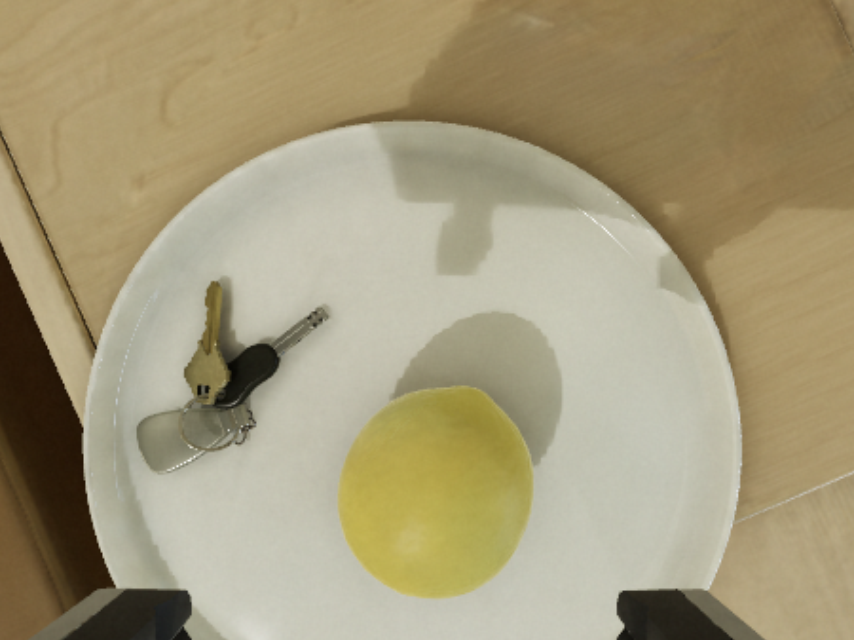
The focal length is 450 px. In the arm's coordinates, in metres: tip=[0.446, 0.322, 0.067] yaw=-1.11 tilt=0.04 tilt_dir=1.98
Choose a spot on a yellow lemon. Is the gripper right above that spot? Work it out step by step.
Yellow lemon: pixel (469, 477)
Where the gripper would land: (419, 518)
Error right in the image ≈ 0.016 m
Error up in the image ≈ 0.011 m
Image right, in the arm's axes = (cos(yaw), sin(yaw)) = (cos(-1.11), sin(-1.11)) = (0.445, -0.896)
Image up, in the arm's axes = (-sin(yaw), cos(yaw)) = (0.896, 0.445)
Move = error right × image right + error up × image up = 0.016 × (0.445, -0.896) + 0.011 × (0.896, 0.445) = (0.017, -0.009) m
Target = tip + move = (0.446, 0.322) + (0.017, -0.009) = (0.463, 0.313) m
Distance to move = √(0.017² + (-0.009)²) = 0.019 m
Lined up (within 0.02 m)? 0.019 < 0.02, so yes
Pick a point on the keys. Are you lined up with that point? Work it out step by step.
Keys: pixel (177, 435)
Where the gripper would land: (419, 518)
Error right in the image ≈ -0.107 m
Error up in the image ≈ 0.013 m
Image right, in the arm's axes = (cos(yaw), sin(yaw)) = (cos(-1.11), sin(-1.11)) = (0.445, -0.896)
Image up, in the arm's axes = (-sin(yaw), cos(yaw)) = (0.896, 0.445)
Move = error right × image right + error up × image up = -0.107 × (0.445, -0.896) + 0.013 × (0.896, 0.445) = (-0.036, 0.102) m
Target = tip + move = (0.446, 0.322) + (-0.036, 0.102) = (0.410, 0.424) m
Distance to move = √((-0.036)² + 0.102²) = 0.108 m
Lined up (within 0.02 m)? 0.108 ≥ 0.02, so no
